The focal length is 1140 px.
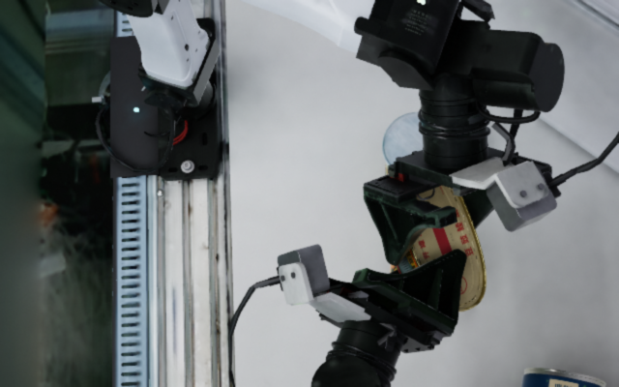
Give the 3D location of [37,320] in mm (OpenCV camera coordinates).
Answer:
(-312, 146, 1312)

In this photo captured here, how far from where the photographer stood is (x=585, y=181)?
1.284 m

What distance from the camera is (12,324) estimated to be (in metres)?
1.314

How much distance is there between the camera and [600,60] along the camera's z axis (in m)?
1.073

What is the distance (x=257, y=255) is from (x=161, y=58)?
266mm

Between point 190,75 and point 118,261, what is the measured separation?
0.256 metres

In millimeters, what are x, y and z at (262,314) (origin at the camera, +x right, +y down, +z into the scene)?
(-52, 136, 1279)

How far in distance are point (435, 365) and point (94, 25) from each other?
0.588 meters

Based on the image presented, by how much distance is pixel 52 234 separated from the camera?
4.396 ft

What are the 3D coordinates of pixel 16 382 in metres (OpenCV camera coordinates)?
(-0.331, 0.214, 1.294)

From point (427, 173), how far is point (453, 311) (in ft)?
0.422

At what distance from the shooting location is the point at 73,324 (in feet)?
4.286

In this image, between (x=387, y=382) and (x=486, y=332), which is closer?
(x=387, y=382)

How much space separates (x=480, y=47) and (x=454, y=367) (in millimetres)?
438

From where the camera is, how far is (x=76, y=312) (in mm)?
1310

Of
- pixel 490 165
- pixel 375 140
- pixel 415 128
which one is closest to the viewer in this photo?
pixel 490 165

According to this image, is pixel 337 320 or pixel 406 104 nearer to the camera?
pixel 337 320

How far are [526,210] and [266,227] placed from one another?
44.1cm

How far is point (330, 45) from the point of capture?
136.3cm

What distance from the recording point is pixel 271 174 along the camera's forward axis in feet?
4.346

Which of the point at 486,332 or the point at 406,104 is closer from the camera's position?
the point at 486,332

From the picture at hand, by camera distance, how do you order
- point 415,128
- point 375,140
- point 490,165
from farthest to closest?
1. point 375,140
2. point 415,128
3. point 490,165

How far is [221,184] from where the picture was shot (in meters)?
1.328
